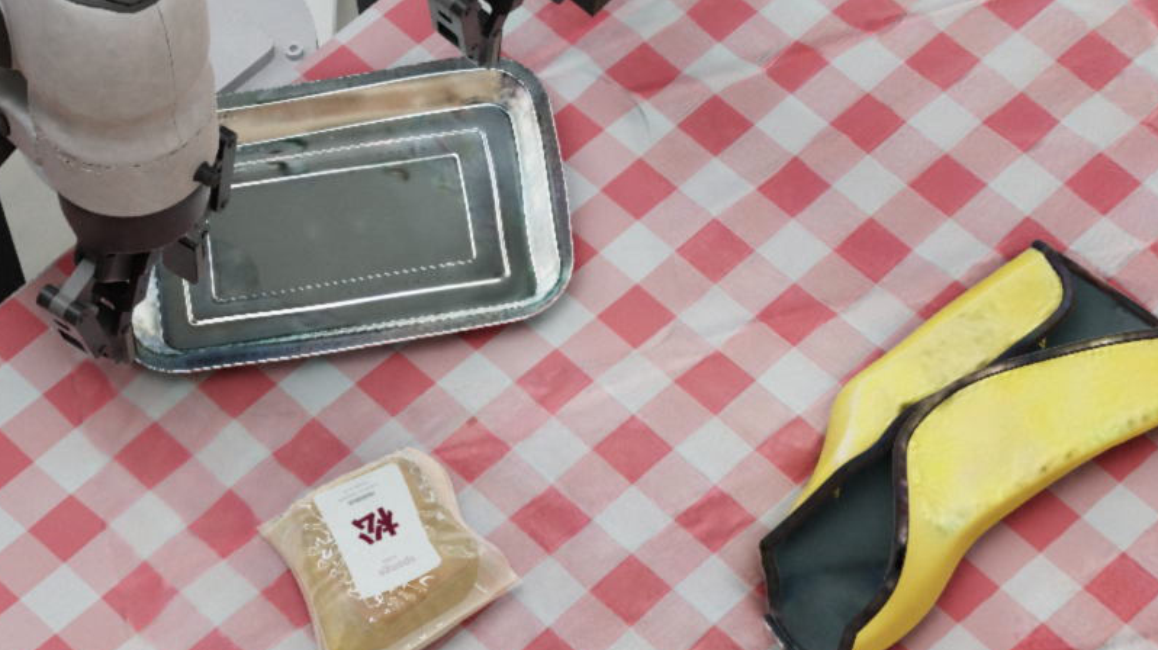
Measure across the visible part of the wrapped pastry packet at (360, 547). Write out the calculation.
Real size ≈ 9.9 cm
Edges: (320, 486), (425, 646)
Size in the image = sqrt((425 - 320)^2 + (646 - 486)^2) = 191 px
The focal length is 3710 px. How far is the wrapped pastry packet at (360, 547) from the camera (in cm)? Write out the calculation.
Distance from the camera = focal length * real size / size in the image = 3710 * 9.9 / 191 = 192.3 cm
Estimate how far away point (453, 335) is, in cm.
200.4
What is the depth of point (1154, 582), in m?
1.91
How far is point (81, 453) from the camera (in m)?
1.97
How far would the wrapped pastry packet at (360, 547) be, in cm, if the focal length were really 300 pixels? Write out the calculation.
Distance from the camera = focal length * real size / size in the image = 300 * 9.9 / 191 = 15.5 cm
